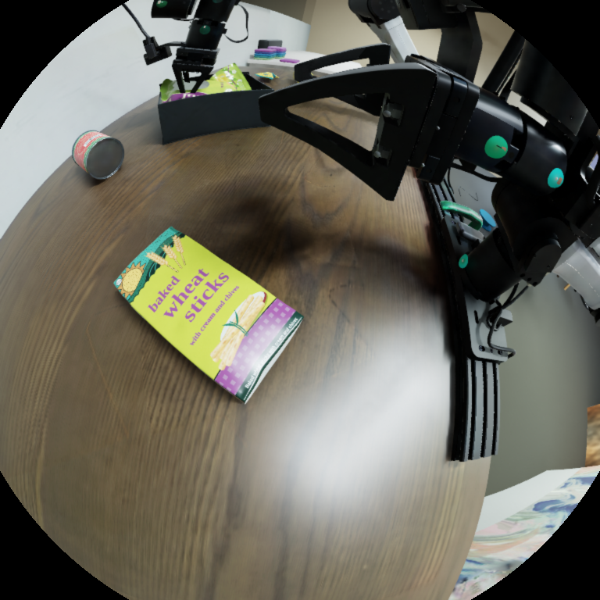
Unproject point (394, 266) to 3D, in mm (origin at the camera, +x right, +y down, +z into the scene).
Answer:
(105, -37, 250)

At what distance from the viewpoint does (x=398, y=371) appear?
0.197m

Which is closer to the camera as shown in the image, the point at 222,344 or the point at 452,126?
the point at 452,126

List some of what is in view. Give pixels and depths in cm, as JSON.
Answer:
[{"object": "green snack box", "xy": [215, 322], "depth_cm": 15.3}, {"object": "red tin can", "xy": [108, 157], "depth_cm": 22.8}, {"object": "black container box", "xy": [210, 110], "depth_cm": 28.6}]

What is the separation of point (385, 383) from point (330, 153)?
18.0 cm

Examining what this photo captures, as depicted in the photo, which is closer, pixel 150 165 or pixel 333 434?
pixel 333 434

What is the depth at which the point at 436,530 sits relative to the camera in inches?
4.93

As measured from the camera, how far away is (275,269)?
0.222 meters

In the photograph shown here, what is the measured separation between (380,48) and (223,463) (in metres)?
0.329

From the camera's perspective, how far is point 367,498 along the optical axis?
0.141 metres

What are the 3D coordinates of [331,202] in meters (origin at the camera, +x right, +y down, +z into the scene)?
(0.040, -0.122, 0.281)

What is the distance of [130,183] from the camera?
0.818 feet

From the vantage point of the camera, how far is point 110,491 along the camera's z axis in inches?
4.11

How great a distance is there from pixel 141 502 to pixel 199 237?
10.00 inches

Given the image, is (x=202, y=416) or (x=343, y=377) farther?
(x=343, y=377)

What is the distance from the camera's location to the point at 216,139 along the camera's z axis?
0.321 meters

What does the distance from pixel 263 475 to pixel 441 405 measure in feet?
0.567

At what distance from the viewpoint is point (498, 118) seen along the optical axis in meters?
0.073
